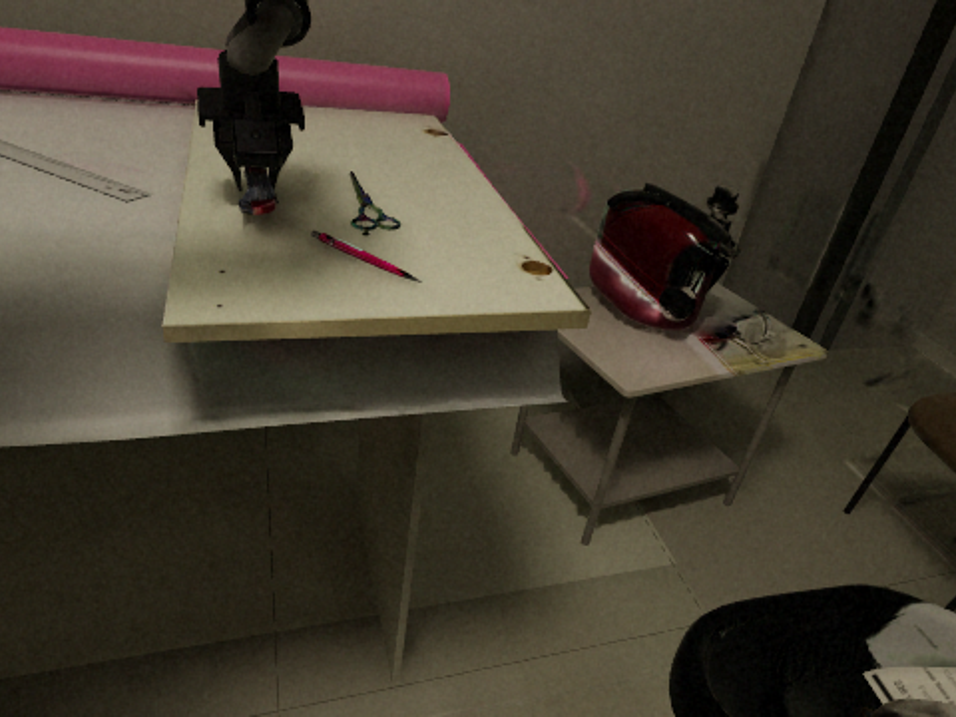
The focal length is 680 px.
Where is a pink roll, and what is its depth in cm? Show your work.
Location: (142, 68)
Edge pixels: (46, 93), (52, 32)
Size in the image = sqrt((52 - 46)**2 + (93 - 32)**2) = 61 px
Physical size ~ 8.6 cm
Distance = focal length * physical size / size in the image = 680 * 8.6 / 61 = 95.9 cm
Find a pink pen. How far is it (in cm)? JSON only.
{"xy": [345, 249], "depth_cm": 70.7}
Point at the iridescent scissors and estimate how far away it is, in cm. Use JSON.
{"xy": [369, 204], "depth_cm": 82.0}
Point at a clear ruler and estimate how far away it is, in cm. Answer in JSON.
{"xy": [116, 188], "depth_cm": 79.4}
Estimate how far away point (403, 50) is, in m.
1.449
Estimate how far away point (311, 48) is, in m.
1.393
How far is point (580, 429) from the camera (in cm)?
178.9
